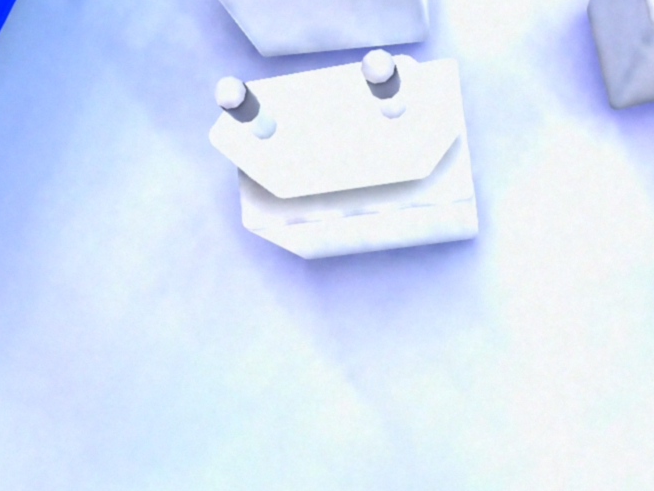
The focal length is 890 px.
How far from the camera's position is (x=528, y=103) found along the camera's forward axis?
18.6cm

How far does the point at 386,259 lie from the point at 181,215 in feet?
0.153

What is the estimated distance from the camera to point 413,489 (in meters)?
0.181

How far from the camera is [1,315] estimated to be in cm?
20.2

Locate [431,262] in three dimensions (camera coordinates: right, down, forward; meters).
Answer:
(0.021, 0.004, 0.186)

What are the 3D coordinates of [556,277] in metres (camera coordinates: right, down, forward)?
(0.046, 0.006, 0.181)

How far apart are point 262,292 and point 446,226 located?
0.156 ft

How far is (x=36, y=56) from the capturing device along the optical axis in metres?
0.208

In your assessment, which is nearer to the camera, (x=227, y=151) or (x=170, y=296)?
(x=227, y=151)

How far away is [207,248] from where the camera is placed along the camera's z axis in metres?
0.195

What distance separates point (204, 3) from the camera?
0.201m

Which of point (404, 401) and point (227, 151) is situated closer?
point (227, 151)

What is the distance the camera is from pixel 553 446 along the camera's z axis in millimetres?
177

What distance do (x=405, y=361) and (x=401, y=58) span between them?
7.9 cm

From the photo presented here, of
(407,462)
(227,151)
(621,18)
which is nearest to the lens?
(227,151)

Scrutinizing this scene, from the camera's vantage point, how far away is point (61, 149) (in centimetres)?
20.4
